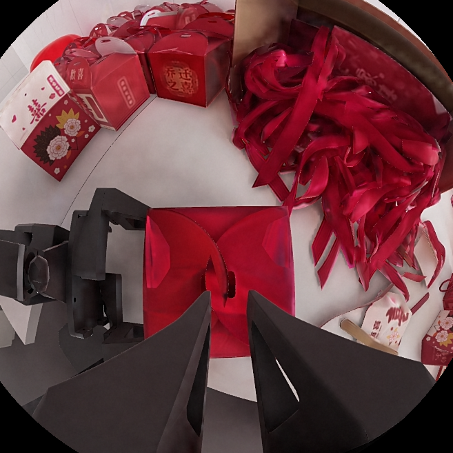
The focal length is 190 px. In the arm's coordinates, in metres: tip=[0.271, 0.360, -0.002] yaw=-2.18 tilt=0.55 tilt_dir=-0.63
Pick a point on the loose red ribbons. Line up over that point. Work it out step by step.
Loose red ribbons: at (310, 94)
Where the gripper would land: (227, 297)
Offset right in the picture ≈ 0.091 m
Offset up in the picture ≈ 0.178 m
Picture right, in the arm's axes = (cos(yaw), sin(yaw)) = (cos(-2.18), sin(-2.18)) = (-0.572, -0.820)
Picture up, in the arm's axes = (-sin(yaw), cos(yaw)) = (0.820, -0.572)
Move = offset right × picture right + offset up × picture up = 0.091 × (-0.572, -0.820) + 0.178 × (0.820, -0.572) = (0.094, -0.176) m
Goal = tip + move = (0.271, 0.360) + (0.094, -0.176) = (0.365, 0.184) m
Length of the move = √(0.094² + (-0.176)²) = 0.200 m
Lined up already (within 0.02 m)? 0.200 ≥ 0.02, so no
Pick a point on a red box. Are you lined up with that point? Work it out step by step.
Red box: at (107, 78)
Where the gripper would land: (227, 297)
Offset right in the picture ≈ -0.152 m
Offset up in the picture ≈ 0.240 m
Picture right, in the arm's axes = (cos(yaw), sin(yaw)) = (cos(-2.18), sin(-2.18)) = (-0.572, -0.820)
Picture up, in the arm's axes = (-sin(yaw), cos(yaw)) = (0.820, -0.572)
Move = offset right × picture right + offset up × picture up = -0.152 × (-0.572, -0.820) + 0.240 × (0.820, -0.572) = (0.284, -0.013) m
Goal = tip + move = (0.271, 0.360) + (0.284, -0.013) = (0.555, 0.347) m
Length of the move = √(0.284² + (-0.013)²) = 0.284 m
Lined up (within 0.02 m)? 0.284 ≥ 0.02, so no
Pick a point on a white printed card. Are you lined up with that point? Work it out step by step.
White printed card: at (392, 307)
Where the gripper would land: (227, 297)
Offset right in the picture ≈ 0.243 m
Offset up in the picture ≈ -0.062 m
Picture right, in the arm's axes = (cos(yaw), sin(yaw)) = (cos(-2.18), sin(-2.18)) = (-0.572, -0.820)
Picture up, in the arm's axes = (-sin(yaw), cos(yaw)) = (0.820, -0.572)
Move = offset right × picture right + offset up × picture up = 0.243 × (-0.572, -0.820) + (-0.062) × (0.820, -0.572) = (-0.190, -0.164) m
Goal = tip + move = (0.271, 0.360) + (-0.190, -0.164) = (0.081, 0.196) m
Length of the move = √((-0.190)² + (-0.164)²) = 0.251 m
Lined up (within 0.02 m)? 0.251 ≥ 0.02, so no
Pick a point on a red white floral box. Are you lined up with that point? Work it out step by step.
Red white floral box: at (54, 120)
Where the gripper would land: (227, 297)
Offset right in the picture ≈ -0.232 m
Offset up in the picture ≈ 0.192 m
Picture right, in the arm's axes = (cos(yaw), sin(yaw)) = (cos(-2.18), sin(-2.18)) = (-0.572, -0.820)
Picture up, in the arm's axes = (-sin(yaw), cos(yaw)) = (0.820, -0.572)
Move = offset right × picture right + offset up × picture up = -0.232 × (-0.572, -0.820) + 0.192 × (0.820, -0.572) = (0.290, 0.080) m
Goal = tip + move = (0.271, 0.360) + (0.290, 0.080) = (0.561, 0.440) m
Length of the move = √(0.290² + 0.080²) = 0.301 m
Lined up (within 0.02 m)? 0.301 ≥ 0.02, so no
